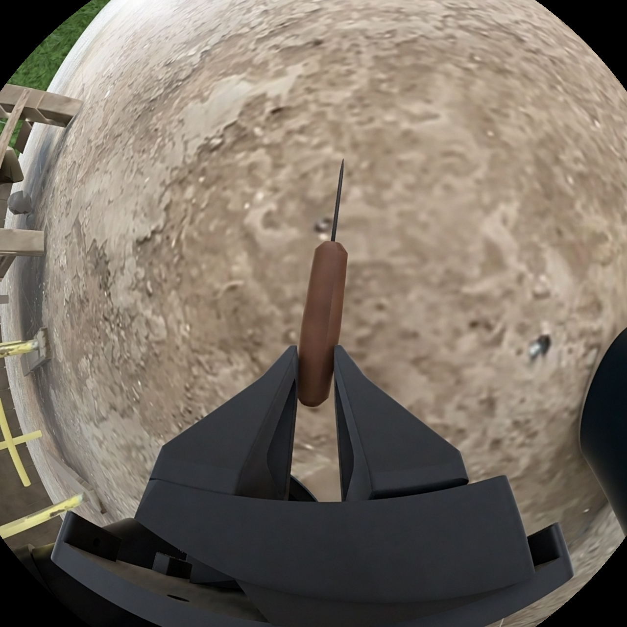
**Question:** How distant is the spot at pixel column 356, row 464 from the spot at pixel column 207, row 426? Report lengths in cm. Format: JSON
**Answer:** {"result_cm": 3.4}

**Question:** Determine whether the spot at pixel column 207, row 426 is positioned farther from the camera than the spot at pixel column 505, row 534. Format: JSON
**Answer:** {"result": true}

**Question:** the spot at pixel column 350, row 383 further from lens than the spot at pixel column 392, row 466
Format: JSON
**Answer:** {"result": true}

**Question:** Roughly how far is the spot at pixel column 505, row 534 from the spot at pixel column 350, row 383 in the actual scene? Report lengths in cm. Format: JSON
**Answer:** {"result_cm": 5.7}

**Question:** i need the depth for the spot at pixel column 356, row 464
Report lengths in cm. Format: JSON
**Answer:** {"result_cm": 5.3}

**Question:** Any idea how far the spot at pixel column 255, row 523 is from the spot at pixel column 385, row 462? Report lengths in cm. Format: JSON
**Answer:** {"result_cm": 2.5}

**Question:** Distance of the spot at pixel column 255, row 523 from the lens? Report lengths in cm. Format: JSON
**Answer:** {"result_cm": 3.2}

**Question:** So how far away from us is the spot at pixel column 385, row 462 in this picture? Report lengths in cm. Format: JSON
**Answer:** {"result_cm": 4.1}

